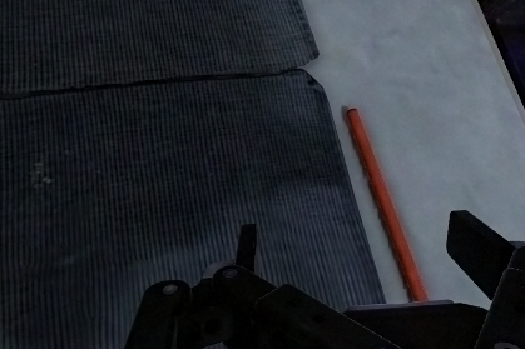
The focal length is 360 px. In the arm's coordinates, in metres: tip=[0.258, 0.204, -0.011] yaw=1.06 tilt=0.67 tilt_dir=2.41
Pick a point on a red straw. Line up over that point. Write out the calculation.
Red straw: pixel (371, 171)
Spot straight below the gripper: (321, 240)
Gap right in the picture ≈ 0.037 m
Gap up in the picture ≈ 0.044 m
Picture right, in the arm's axes = (cos(yaw), sin(yaw)) = (cos(1.06), sin(1.06)) = (0.489, 0.872)
Picture up, in the arm's axes = (-sin(yaw), cos(yaw)) = (-0.872, 0.489)
Move = gap right * picture right + gap up * picture up = 0.037 * (0.489, 0.872) + 0.044 * (-0.872, 0.489) = (-0.020, 0.054) m
Target = tip + move = (0.258, 0.204) + (-0.020, 0.054) = (0.238, 0.258) m
Distance to move = sqrt((-0.020)^2 + 0.054^2) = 0.058 m
Lined up already (within 0.02 m)? 0.058 >= 0.02, so no
